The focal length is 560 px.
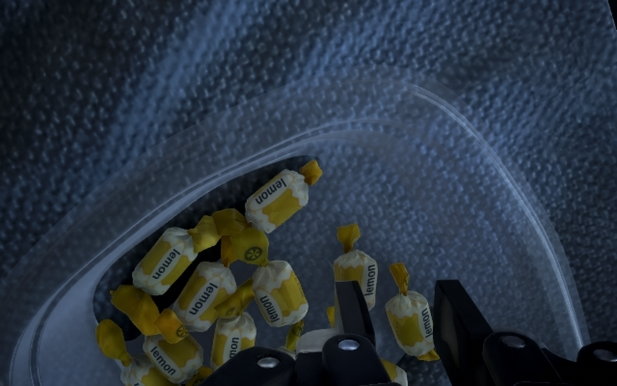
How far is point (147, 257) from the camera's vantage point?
7.79 inches

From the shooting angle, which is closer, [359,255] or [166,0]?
[166,0]

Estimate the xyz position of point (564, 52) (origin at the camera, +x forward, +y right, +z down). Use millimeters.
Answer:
(214, 99, -54)

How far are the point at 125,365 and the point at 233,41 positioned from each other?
12.3 cm

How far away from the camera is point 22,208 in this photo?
0.636 ft

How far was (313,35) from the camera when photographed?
0.198 m

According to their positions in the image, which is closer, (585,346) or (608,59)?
(585,346)

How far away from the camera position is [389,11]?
202mm

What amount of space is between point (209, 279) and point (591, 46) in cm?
17.0

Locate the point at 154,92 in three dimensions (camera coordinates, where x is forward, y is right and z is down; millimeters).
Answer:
(191, -53, -35)

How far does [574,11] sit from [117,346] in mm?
212

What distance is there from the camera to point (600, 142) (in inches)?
8.93

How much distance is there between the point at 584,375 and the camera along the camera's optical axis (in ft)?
0.388

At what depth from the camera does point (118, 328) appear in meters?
0.207

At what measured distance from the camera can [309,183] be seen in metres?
0.201

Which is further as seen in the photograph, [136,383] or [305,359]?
[136,383]

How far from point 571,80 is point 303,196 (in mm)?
115
